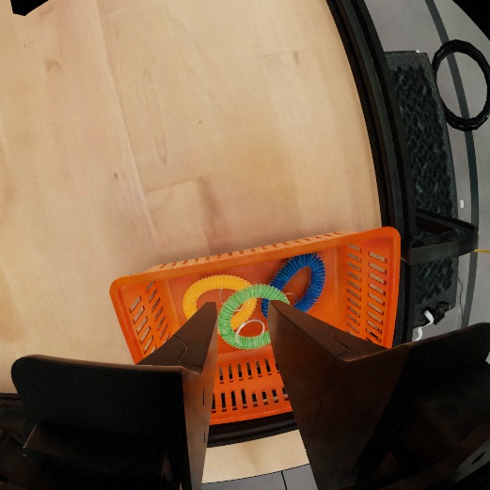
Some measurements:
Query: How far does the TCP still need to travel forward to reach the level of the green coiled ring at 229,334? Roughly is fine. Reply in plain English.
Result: Looks like 0.06 m.
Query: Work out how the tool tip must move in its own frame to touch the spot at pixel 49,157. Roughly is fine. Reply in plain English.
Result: I'd say 0.12 m left, 0.07 m up and 0.09 m forward.
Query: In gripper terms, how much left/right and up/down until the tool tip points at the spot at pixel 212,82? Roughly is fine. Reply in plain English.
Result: Adjust 0.01 m left and 0.11 m up.
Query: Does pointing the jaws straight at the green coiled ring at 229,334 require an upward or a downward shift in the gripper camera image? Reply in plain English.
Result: Should be down.
